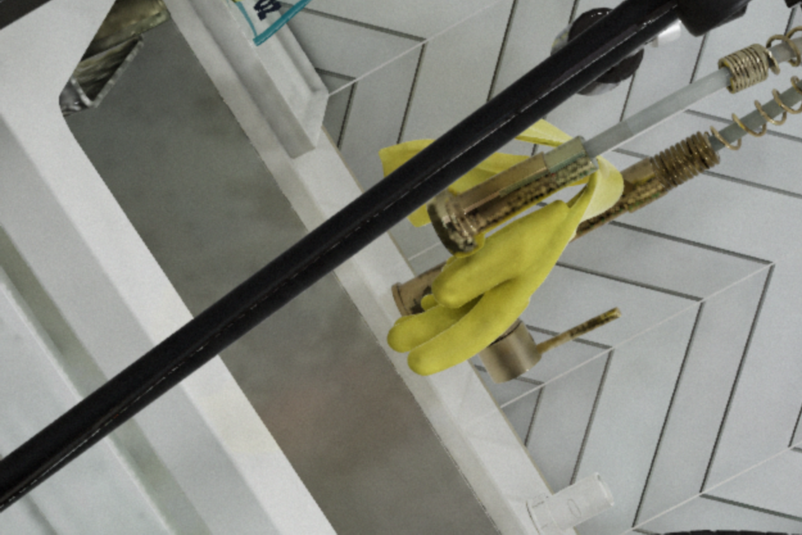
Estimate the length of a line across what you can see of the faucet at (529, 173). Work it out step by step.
Physical size ≈ 12.1 cm
Opposite edges: (437, 235), (583, 137)
Apparent size = √((583 − 437)² + (235 − 137)²) = 176 px
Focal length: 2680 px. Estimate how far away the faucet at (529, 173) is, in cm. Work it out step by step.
Depth = focal length × physical size / apparent size = 2680 × 12.1 / 176 = 184.2 cm
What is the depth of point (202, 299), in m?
2.01
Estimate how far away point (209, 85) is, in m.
1.96
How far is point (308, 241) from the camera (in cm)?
119.5
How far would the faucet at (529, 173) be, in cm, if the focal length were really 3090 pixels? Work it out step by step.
Depth = focal length × physical size / apparent size = 3090 × 12.1 / 176 = 212.4 cm
